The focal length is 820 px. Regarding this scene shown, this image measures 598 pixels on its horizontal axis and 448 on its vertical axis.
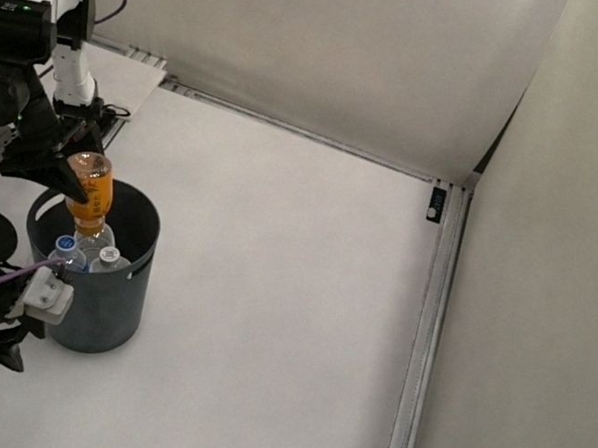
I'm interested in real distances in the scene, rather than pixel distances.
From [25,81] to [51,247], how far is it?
362 millimetres

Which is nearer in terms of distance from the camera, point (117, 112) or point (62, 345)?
point (62, 345)

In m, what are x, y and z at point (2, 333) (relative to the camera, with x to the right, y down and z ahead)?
(-0.346, 0.129, 0.987)

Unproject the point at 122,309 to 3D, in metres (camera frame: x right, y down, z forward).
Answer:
(-0.276, 0.136, 1.310)

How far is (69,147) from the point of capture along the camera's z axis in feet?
4.022

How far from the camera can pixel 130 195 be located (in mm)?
1330

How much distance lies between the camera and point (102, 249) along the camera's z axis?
128.5 centimetres

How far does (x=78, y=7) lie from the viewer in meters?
1.319

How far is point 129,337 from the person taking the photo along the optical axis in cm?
140.7

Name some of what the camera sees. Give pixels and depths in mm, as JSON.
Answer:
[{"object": "orange plastic bottle", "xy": [95, 167], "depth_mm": 1188}]

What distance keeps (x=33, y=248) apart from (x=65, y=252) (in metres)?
0.057

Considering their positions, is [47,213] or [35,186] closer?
[47,213]

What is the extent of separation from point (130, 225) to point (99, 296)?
6.51 inches

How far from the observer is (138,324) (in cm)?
142.0

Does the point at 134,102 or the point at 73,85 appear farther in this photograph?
the point at 134,102

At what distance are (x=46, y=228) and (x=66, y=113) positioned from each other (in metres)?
0.327

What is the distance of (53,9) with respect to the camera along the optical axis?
1.175m

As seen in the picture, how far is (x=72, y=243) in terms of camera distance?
126.6 centimetres
